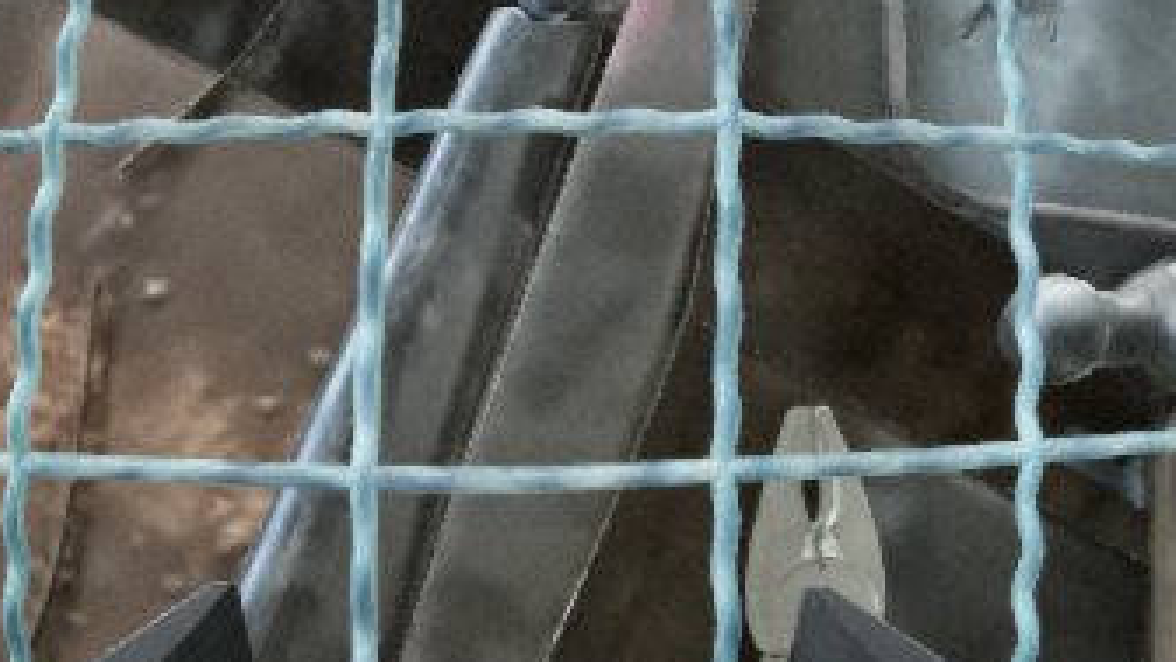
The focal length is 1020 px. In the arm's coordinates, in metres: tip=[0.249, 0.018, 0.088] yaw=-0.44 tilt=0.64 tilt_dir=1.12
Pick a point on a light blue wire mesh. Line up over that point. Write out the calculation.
Light blue wire mesh: at (932, 460)
Where the gripper would land: (515, 592)
Gap right in the picture ≈ 0.049 m
Gap up in the picture ≈ 0.020 m
Picture right, in the arm's axes = (cos(yaw), sin(yaw)) = (cos(-0.44), sin(-0.44)) = (0.905, -0.426)
Picture up, in the arm's axes = (-sin(yaw), cos(yaw)) = (0.426, 0.905)
Move = gap right · picture right + gap up · picture up = 0.049 · (0.905, -0.426) + 0.020 · (0.426, 0.905) = (0.053, -0.003) m
Target = tip + move = (0.249, 0.018) + (0.053, -0.003) = (0.302, 0.015) m
Distance to move = √(0.053² + (-0.003)²) = 0.053 m
Lined up already (within 0.02 m)? 0.053 ≥ 0.02, so no
